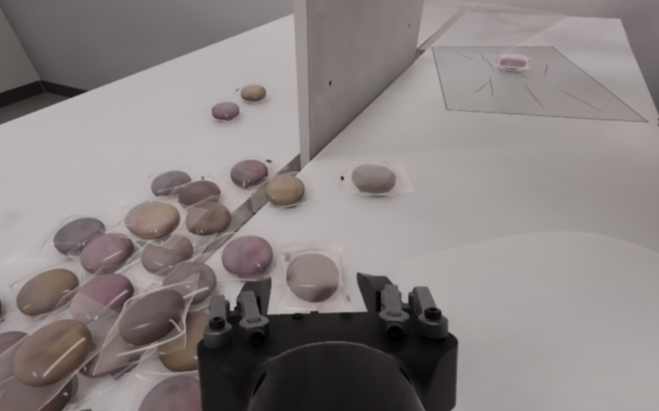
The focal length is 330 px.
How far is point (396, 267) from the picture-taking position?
30.4 cm

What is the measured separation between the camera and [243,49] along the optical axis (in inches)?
32.85

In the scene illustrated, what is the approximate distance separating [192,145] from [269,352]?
1.385ft

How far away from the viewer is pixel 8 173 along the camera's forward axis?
0.402 m

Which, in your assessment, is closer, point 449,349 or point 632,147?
point 449,349

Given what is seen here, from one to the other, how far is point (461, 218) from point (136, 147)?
1.440ft

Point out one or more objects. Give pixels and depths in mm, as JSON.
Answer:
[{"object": "yellowish wrapped disc", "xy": [170, 230], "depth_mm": 283}]

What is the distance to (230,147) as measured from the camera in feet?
1.514

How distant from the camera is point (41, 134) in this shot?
48.5cm

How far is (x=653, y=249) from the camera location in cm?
33.1

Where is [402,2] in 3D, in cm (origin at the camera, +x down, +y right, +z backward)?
(-33.5, 11.8, -58.4)

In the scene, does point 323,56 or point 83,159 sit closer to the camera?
point 323,56

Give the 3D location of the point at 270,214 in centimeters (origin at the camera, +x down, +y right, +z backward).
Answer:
(1.0, -6.6, -35.7)

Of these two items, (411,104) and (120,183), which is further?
(411,104)

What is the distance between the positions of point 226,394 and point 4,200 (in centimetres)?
44.5

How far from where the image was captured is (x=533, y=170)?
0.432 m

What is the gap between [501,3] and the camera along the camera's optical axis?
1135 mm

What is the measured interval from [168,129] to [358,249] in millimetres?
370
